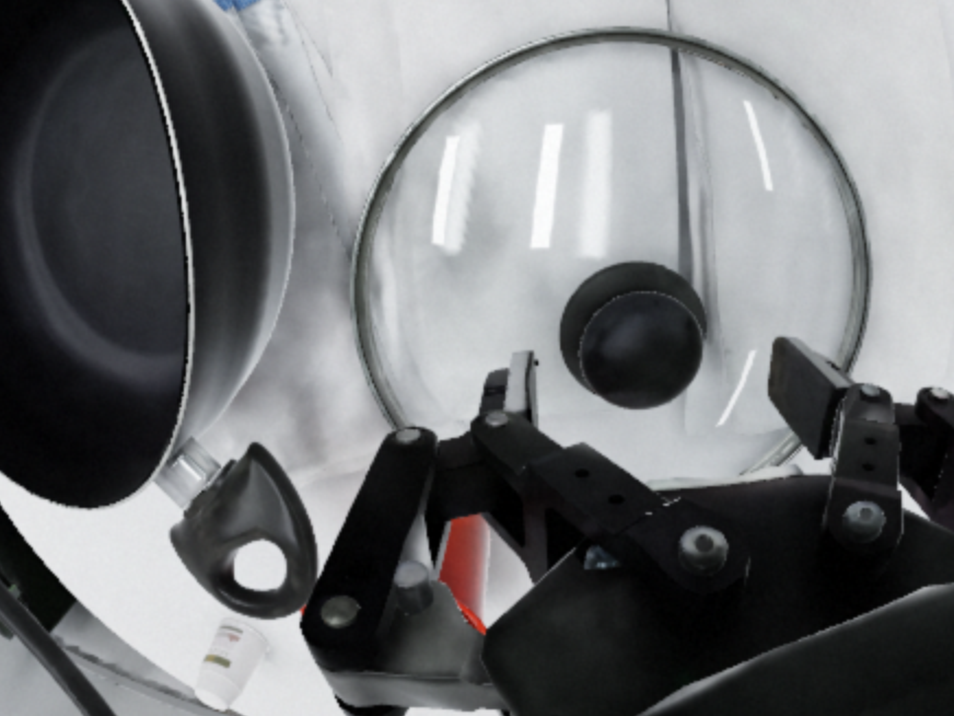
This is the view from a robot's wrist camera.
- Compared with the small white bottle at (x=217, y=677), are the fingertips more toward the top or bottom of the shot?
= top
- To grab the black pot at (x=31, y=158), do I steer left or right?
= left
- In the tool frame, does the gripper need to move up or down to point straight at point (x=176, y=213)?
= up
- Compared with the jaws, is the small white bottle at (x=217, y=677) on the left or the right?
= left
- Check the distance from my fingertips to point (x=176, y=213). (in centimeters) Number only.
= 23.3
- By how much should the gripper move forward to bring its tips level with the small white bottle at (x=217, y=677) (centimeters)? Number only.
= 2.2
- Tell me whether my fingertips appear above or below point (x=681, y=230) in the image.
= below
